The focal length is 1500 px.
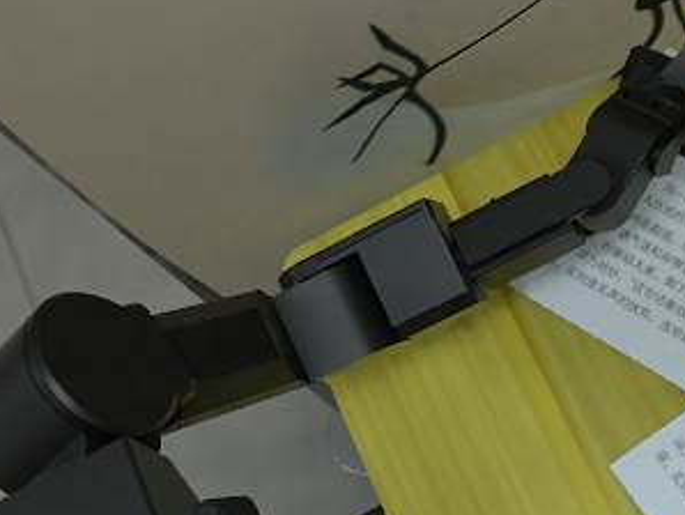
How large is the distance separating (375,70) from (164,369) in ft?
1.186

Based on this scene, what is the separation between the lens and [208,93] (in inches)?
48.97

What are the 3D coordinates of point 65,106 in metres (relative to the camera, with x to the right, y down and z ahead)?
(-0.221, -0.120, 1.203)

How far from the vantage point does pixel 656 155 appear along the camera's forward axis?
1.286 metres

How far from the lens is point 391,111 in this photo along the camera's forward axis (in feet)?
4.503

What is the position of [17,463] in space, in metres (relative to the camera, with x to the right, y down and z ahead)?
(-0.224, 0.142, 1.035)

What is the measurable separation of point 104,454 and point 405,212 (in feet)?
1.416

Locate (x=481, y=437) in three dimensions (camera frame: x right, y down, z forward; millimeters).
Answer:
(134, 174, 1439)

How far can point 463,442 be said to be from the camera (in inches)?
56.82

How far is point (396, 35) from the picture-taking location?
126.6cm

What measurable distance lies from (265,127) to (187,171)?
0.278ft

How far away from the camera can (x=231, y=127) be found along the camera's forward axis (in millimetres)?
1301

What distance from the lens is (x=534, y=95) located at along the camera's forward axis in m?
1.491

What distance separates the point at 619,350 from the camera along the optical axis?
142.7 centimetres

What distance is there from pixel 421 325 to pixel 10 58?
0.428 m

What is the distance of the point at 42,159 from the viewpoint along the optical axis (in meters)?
1.300
